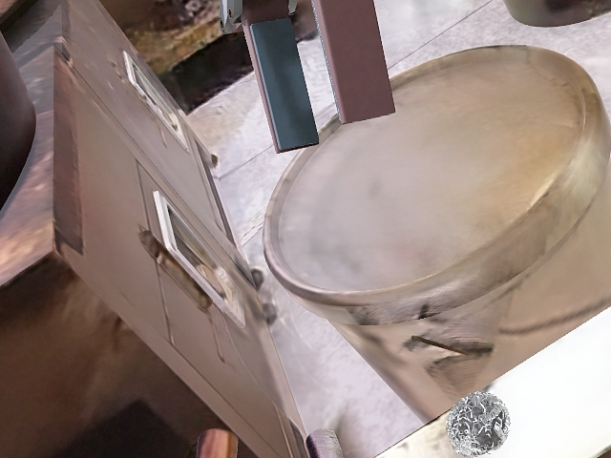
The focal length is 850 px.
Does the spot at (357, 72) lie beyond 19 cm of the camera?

yes

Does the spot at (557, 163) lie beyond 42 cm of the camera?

yes

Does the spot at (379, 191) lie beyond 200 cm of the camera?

no

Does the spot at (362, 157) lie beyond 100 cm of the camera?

no

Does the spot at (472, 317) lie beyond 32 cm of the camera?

yes

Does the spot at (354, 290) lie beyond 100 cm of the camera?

no

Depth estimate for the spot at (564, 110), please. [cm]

roughly 67 cm

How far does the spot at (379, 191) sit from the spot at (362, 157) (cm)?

roughly 6 cm

